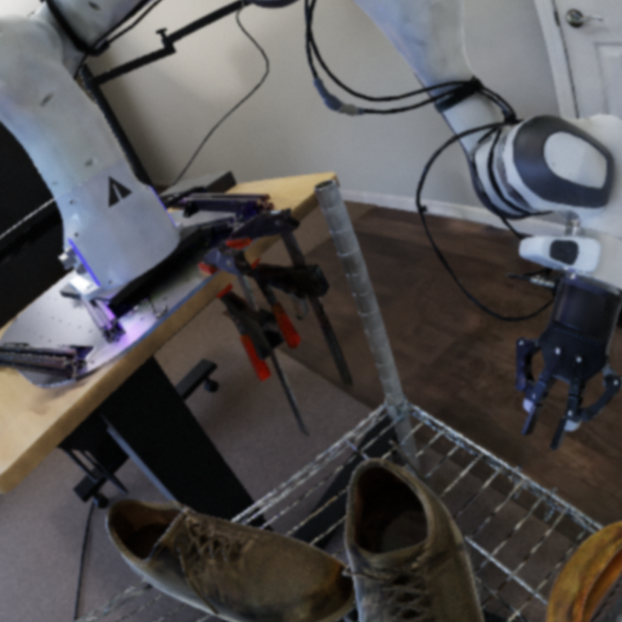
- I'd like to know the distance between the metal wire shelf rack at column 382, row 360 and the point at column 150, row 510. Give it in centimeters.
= 32.3
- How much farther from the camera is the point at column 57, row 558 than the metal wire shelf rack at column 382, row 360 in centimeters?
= 65.6
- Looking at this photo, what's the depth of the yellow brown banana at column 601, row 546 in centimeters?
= 28.7
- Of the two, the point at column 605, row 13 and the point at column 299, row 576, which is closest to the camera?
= point at column 299, row 576
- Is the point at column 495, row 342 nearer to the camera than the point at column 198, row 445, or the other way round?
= point at column 198, row 445
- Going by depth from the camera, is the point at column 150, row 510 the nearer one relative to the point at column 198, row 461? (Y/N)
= Y.
